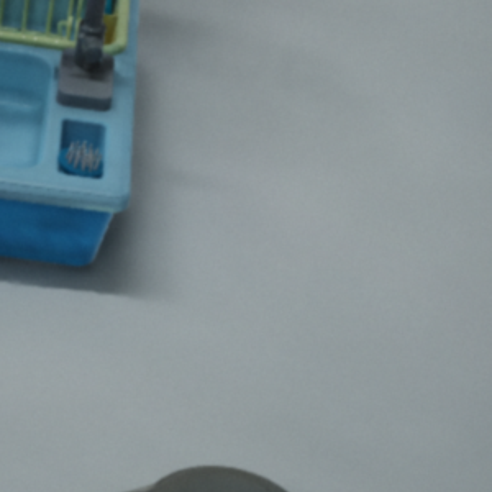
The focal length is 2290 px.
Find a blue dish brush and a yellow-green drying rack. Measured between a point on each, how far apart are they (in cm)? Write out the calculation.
Blue dish brush: pixel (82, 158), depth ≈ 201.8 cm
Yellow-green drying rack: pixel (53, 40), depth ≈ 217.0 cm
Offset across the image ≈ 12.2 cm
Depth offset = 217.0 - 201.8 = 15.2 cm
Distance = sqrt(offset across the image^2 + depth offset^2) = sqrt(12.2^2 + 15.2^2) = 19.5 cm
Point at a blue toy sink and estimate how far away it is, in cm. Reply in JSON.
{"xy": [15, 89], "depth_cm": 218.1}
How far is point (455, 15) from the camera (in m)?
2.586
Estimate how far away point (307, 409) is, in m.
1.953
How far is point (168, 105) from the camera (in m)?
2.316
